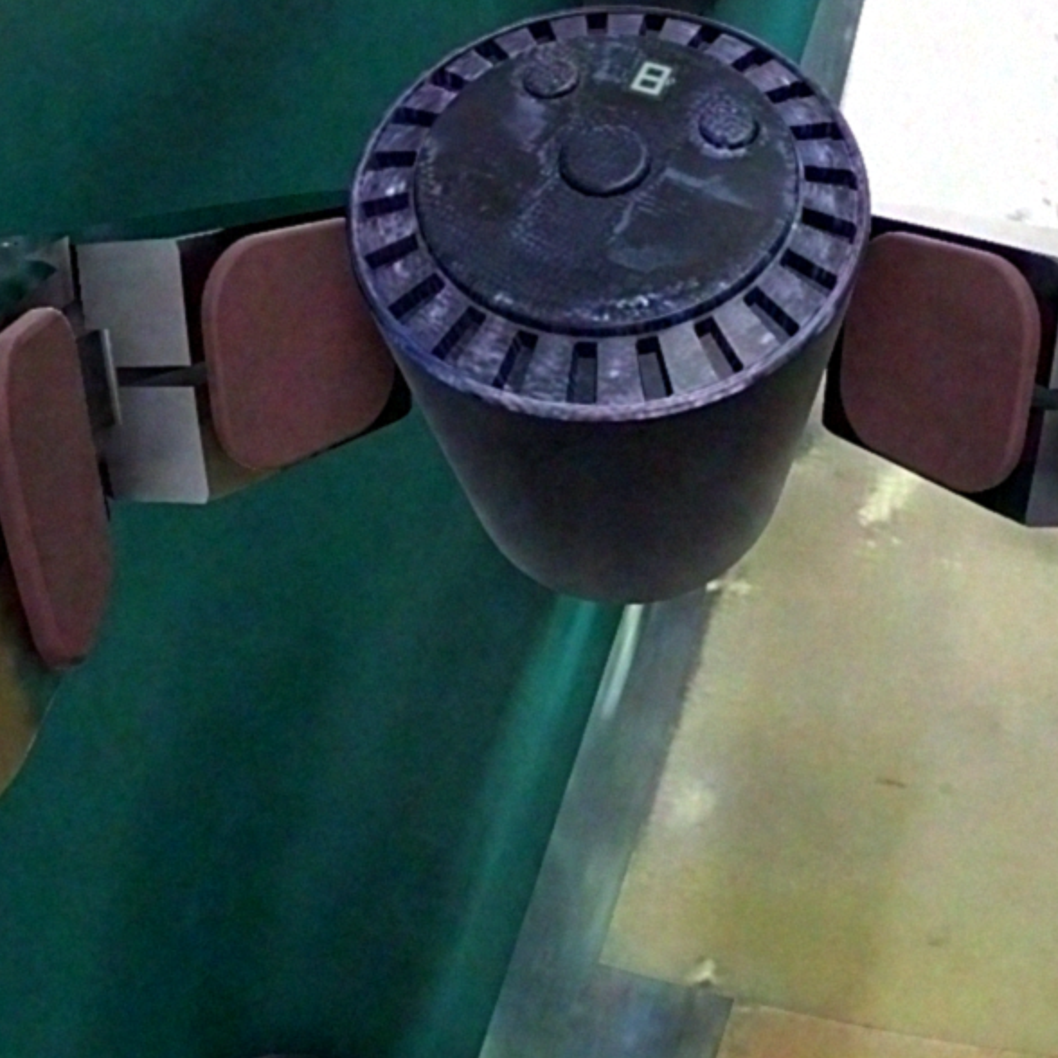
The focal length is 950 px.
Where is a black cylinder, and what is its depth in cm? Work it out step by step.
Position in the image: (609, 168)
Edge pixels: (417, 401), (867, 167)
Span in pixels = √((867 − 417)² + (401 − 167)²) = 507 px
Real span ≈ 5.8 cm
Depth = focal length × real span ÷ span in pixels = 950 × 5.8 ÷ 507 = 10.9 cm
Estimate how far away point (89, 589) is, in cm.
7.6
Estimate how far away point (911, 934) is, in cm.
18.6
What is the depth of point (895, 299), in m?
0.118
